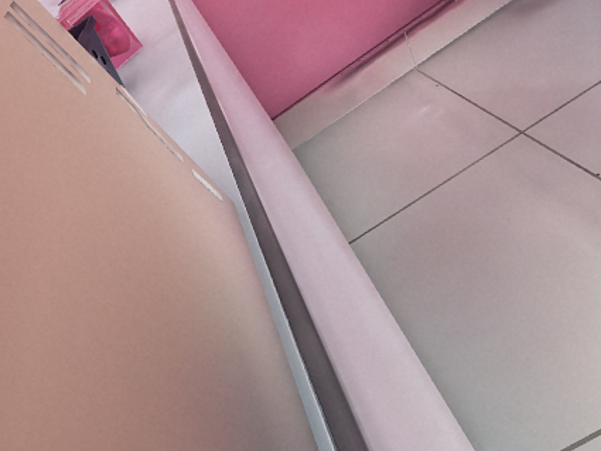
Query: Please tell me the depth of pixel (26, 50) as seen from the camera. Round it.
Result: 0.09 m
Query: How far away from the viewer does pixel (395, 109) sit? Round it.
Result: 1.32 m
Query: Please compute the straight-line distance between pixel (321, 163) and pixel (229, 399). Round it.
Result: 1.26 m
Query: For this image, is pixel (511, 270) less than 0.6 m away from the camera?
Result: No
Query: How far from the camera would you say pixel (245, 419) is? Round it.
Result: 0.10 m
